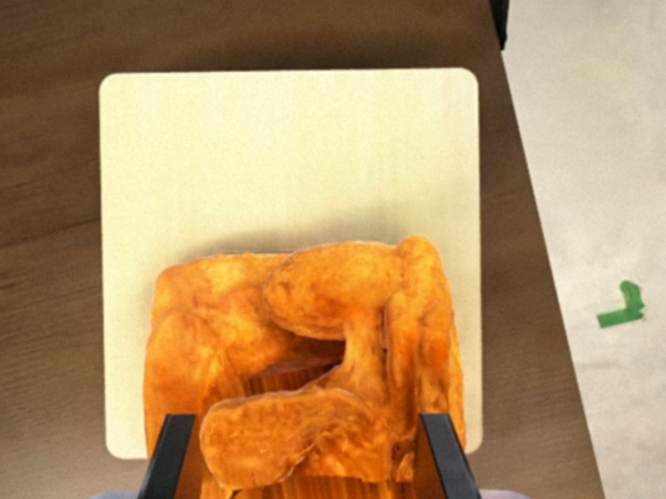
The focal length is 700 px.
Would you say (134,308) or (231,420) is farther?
(134,308)

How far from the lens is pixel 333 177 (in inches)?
10.78

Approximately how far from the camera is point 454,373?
216mm

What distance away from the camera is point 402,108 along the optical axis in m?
0.276

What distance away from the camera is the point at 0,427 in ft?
1.214

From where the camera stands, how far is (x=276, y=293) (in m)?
0.229

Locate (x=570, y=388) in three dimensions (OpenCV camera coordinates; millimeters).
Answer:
(130, 76, 385)

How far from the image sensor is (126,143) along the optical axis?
0.889 ft

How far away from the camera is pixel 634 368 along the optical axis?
1.108m

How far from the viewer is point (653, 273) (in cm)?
111.5

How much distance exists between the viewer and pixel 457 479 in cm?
13.8

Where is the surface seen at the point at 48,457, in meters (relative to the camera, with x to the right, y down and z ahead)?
(-0.156, 0.114, 0.370)

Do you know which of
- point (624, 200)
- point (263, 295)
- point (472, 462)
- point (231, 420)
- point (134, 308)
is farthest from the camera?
point (624, 200)

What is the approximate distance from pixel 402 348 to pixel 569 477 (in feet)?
0.740

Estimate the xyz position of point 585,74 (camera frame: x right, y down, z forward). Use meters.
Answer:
(0.391, -0.270, 1.123)

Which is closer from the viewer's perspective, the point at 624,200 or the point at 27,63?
the point at 27,63

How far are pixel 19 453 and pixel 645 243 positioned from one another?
1.004 metres

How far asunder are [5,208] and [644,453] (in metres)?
1.045

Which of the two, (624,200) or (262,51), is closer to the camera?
(262,51)

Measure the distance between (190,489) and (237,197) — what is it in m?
0.142

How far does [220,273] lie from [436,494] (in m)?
0.122

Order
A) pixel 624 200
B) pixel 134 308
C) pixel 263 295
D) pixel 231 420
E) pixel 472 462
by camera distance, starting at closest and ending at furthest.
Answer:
pixel 231 420 < pixel 263 295 < pixel 134 308 < pixel 472 462 < pixel 624 200

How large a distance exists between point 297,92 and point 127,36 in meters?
0.158
